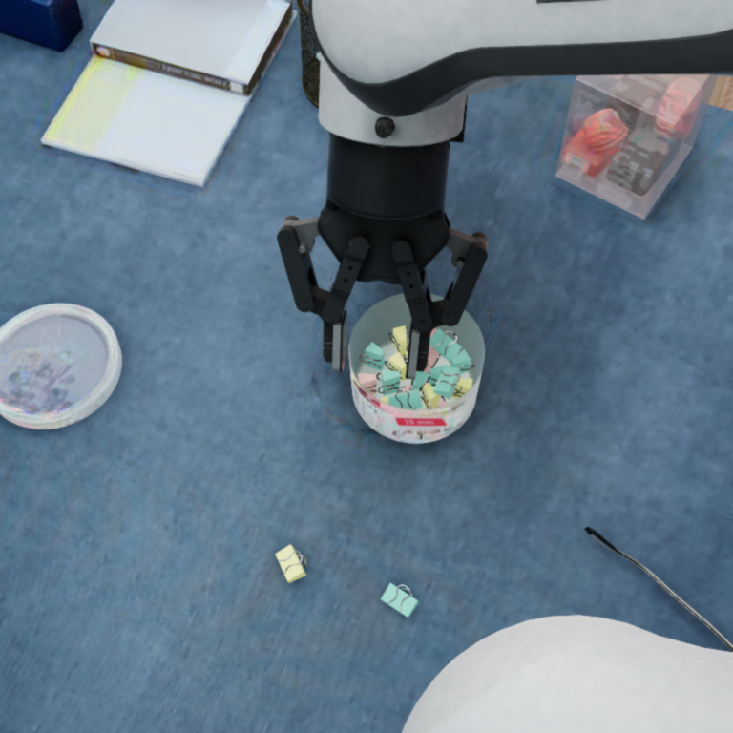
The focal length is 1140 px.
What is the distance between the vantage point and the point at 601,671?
32.8 centimetres

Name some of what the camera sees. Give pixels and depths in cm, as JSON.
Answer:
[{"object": "binder clip", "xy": [435, 343], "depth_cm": 80.7}]

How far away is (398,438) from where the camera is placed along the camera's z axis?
0.79 meters

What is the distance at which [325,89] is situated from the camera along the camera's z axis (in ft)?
2.19

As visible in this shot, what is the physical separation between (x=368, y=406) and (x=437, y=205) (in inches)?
5.97

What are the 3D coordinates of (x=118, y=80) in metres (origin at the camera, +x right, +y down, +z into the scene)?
(-0.210, -0.243, 0.972)

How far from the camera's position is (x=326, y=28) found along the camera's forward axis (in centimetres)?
52.8

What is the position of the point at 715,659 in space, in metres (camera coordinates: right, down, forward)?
(0.102, 0.085, 0.333)

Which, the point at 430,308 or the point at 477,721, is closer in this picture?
the point at 477,721

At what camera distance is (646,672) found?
0.33 metres

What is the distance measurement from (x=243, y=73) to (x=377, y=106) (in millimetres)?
439

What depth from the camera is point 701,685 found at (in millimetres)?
319

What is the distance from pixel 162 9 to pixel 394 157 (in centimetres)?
42.2

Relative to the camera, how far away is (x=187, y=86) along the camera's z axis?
968 millimetres

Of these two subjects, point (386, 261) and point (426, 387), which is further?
point (426, 387)

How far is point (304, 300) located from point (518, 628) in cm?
42.2

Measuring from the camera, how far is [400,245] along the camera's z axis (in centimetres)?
71.6

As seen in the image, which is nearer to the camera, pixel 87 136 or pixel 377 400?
pixel 377 400
